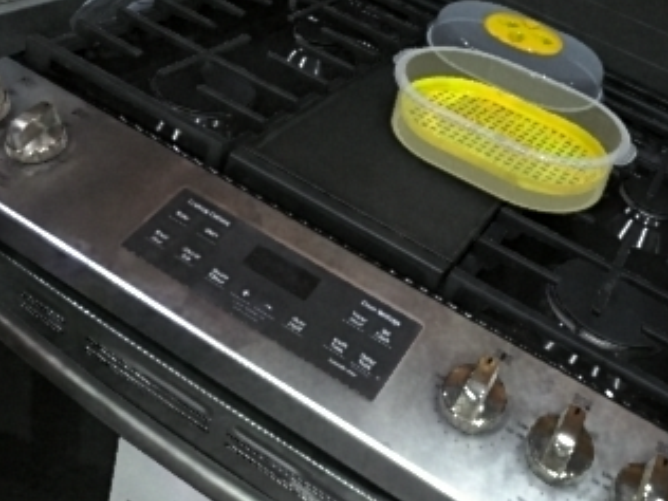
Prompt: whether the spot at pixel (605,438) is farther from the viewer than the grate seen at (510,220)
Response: Nope.

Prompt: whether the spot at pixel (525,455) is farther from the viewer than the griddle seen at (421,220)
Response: Nope.

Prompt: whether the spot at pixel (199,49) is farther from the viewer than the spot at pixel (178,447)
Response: Yep.

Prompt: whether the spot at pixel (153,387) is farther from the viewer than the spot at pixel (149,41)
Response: Nope.

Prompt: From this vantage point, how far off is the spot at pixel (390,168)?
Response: 0.801 m.

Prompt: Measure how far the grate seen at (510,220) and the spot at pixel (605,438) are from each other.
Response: 0.226 m.

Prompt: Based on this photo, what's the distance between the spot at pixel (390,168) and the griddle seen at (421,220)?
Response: 0.080 m.

